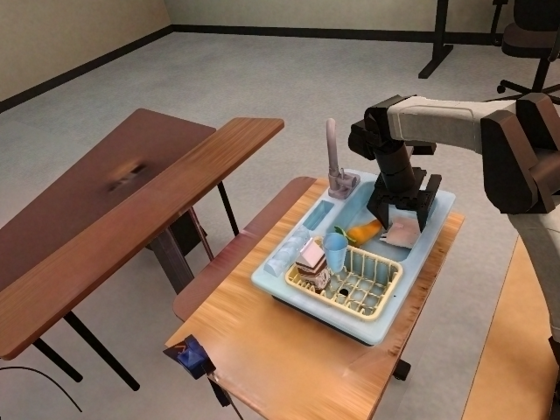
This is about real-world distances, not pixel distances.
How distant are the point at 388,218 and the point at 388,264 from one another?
0.197 m

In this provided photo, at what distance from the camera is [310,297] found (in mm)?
660

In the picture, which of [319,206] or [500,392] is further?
[319,206]

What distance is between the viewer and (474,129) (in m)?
0.474

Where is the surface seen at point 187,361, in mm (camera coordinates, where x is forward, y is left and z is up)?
(620, 153, -252)

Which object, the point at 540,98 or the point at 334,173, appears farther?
the point at 334,173

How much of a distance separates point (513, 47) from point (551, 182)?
2022 mm

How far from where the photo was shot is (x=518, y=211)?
45.4 cm

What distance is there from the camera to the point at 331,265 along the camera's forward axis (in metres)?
0.711

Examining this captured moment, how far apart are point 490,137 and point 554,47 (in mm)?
1945

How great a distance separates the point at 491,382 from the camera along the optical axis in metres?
0.610

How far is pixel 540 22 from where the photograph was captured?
1.871 m

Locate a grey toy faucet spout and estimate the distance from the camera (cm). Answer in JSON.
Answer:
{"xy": [333, 147], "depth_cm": 77.9}

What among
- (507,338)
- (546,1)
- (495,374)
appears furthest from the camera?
(546,1)

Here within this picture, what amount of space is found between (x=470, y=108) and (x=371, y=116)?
0.176 metres

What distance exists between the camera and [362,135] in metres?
0.704

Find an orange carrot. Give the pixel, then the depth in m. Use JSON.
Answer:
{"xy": [355, 241], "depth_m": 0.754}

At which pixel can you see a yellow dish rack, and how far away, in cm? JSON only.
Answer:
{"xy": [290, 281], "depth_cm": 68.4}

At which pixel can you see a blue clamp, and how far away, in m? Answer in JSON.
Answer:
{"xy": [188, 355], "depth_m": 0.628}

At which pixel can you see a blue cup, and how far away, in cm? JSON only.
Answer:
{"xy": [335, 258], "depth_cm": 69.1}

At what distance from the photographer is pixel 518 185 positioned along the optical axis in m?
0.438

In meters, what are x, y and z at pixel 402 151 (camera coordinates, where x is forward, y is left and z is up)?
(0.668, -0.220, 0.104)
